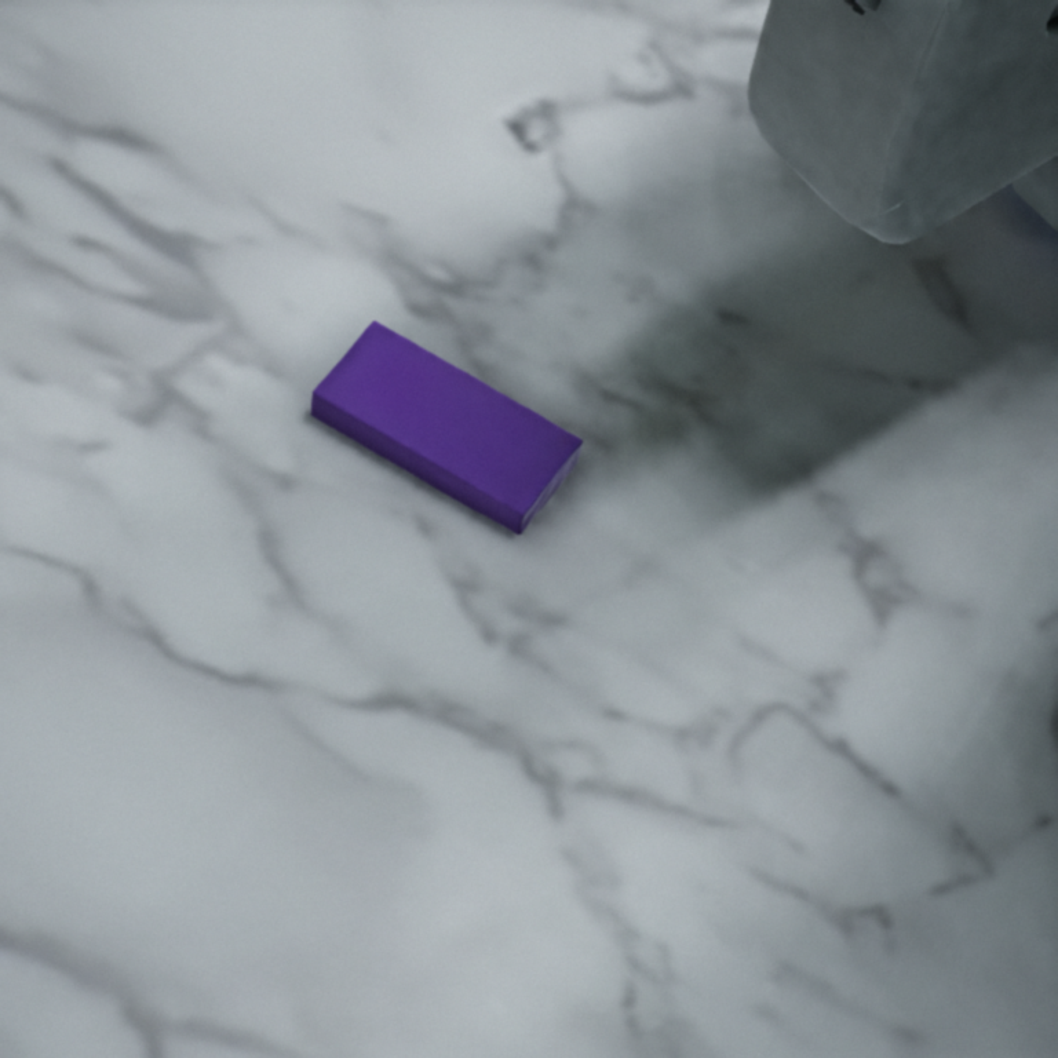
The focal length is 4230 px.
* **the purple block measured length:** 1.7 in
* **the purple block depth:** 28.4 in
* **width of the purple block:** 0.8 in
